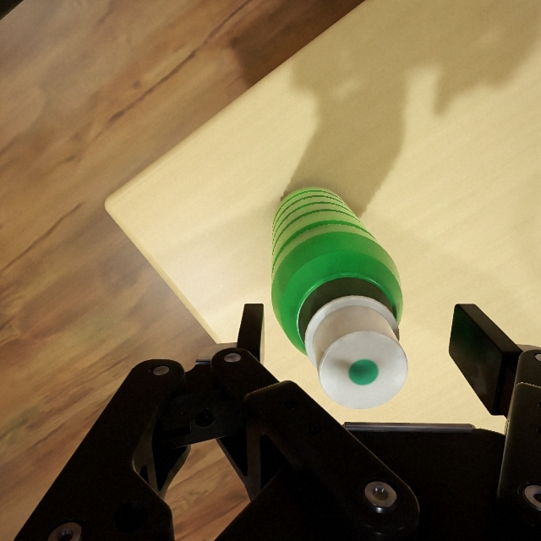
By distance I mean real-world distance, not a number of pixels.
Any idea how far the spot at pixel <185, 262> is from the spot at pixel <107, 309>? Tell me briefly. About 56.9 centimetres.
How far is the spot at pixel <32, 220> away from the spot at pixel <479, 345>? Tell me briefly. roughly 84.0 centimetres
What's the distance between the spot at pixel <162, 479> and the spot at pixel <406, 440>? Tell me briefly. Looks like 6.0 centimetres.
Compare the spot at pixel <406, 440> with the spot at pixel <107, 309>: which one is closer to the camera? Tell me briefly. That would be the spot at pixel <406, 440>.
